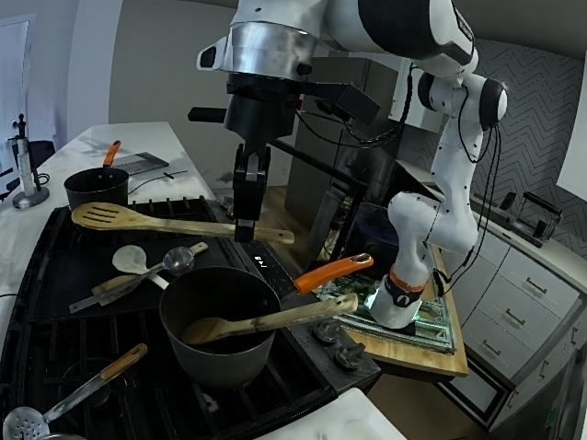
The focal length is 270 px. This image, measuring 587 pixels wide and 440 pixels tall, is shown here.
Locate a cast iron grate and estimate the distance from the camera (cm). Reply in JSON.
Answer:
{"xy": [318, 376], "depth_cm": 37.2}

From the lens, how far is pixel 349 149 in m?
1.610

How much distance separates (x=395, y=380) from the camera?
130.3 centimetres

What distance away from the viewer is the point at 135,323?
1.356 ft

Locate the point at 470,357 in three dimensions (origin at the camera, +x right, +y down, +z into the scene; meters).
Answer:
(1.240, 0.997, 1.440)

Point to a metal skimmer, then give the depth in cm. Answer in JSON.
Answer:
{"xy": [137, 355], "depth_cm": 32.7}

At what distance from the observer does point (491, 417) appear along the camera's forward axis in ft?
3.231

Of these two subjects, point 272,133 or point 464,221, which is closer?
point 272,133

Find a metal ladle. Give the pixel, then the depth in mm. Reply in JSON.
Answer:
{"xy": [180, 264], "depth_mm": 557}

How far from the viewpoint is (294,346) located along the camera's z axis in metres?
0.423

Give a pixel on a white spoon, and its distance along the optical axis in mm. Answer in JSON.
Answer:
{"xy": [136, 258], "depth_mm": 536}

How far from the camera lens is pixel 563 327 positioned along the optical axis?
853 millimetres

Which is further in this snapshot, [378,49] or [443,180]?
[443,180]

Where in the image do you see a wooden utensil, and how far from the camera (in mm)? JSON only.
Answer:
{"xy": [213, 229], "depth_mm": 308}

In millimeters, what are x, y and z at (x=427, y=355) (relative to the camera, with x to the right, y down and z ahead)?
(405, 423, 681)

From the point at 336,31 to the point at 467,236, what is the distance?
0.547 metres

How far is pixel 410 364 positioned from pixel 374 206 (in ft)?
2.038

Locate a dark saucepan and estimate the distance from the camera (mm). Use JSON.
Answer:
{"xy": [224, 292], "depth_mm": 431}

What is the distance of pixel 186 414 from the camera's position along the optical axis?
1.034 ft

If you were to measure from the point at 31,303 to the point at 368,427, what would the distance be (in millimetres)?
646

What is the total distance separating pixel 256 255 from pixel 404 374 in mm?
587

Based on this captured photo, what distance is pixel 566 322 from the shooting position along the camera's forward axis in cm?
84.1

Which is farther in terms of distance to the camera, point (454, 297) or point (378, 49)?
point (454, 297)
